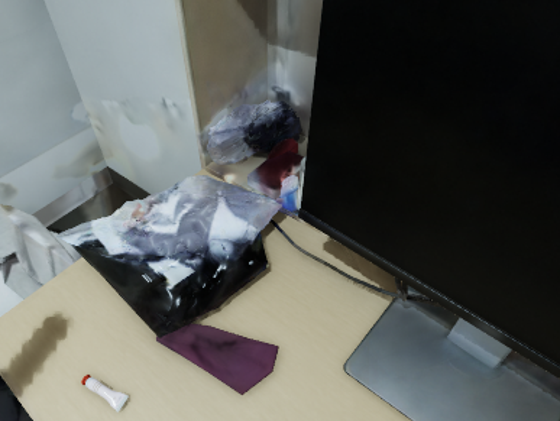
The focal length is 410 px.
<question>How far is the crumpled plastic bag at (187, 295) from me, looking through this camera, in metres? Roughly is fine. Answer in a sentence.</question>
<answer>It's roughly 0.64 meters from the lens.</answer>
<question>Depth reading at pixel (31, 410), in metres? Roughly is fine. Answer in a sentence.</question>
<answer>Pixel (31, 410) sits about 0.53 meters away.</answer>
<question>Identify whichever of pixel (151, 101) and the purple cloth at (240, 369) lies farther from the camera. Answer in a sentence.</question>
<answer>Pixel (151, 101) sits farther back.</answer>
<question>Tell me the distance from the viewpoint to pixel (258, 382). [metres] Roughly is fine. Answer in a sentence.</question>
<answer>The depth is 0.57 meters.</answer>
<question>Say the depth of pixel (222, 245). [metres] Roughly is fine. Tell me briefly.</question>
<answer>Roughly 0.70 meters from the viewpoint.</answer>
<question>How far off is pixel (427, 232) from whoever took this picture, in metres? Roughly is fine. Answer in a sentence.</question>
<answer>The depth is 0.46 meters.</answer>
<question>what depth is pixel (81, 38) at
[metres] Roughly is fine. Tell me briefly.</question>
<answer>Maybe 1.43 meters.</answer>
